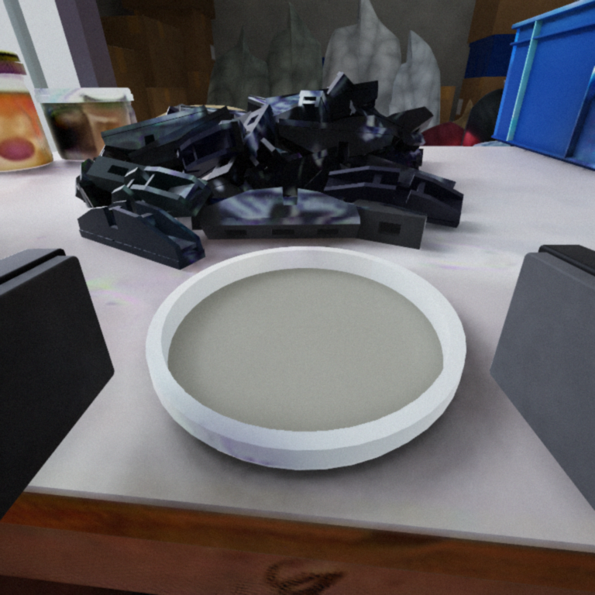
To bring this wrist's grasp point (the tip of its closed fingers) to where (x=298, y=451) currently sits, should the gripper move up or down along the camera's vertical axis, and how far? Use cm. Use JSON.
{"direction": "down", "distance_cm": 2.3}

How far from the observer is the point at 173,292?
105 millimetres

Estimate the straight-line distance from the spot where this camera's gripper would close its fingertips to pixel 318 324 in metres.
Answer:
0.04

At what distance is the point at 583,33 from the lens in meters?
0.30

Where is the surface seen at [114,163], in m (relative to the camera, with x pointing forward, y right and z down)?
(0.191, -0.105, -0.077)

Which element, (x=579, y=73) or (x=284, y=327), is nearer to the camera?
(x=284, y=327)

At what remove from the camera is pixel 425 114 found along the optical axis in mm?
243

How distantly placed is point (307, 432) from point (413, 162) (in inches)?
9.78

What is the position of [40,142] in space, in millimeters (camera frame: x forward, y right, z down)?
(332, -256, -155)

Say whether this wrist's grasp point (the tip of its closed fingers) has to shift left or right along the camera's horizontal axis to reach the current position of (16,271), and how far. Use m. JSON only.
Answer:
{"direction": "left", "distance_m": 0.043}

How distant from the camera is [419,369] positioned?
8.6 cm

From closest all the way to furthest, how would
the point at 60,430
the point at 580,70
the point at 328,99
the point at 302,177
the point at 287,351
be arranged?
the point at 60,430 < the point at 287,351 < the point at 302,177 < the point at 328,99 < the point at 580,70

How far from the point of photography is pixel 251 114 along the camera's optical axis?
21.4 cm

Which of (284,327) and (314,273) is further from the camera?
(314,273)

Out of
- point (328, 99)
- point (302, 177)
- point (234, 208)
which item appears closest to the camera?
point (234, 208)

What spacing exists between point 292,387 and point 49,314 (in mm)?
51

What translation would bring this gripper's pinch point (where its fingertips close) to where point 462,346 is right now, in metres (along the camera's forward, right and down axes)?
(0.017, 0.040, 0.008)

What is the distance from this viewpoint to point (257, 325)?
0.10m

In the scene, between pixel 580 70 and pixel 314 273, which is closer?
pixel 314 273

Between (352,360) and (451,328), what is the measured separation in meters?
0.03

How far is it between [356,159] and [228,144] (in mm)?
93

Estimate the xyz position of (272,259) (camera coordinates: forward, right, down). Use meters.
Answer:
(0.131, -0.010, -0.015)

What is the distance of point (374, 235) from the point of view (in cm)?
16.3

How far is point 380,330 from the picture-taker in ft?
0.33

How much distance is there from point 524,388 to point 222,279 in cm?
9.5

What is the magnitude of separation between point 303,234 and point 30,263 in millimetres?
123

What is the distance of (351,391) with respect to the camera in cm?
8.0
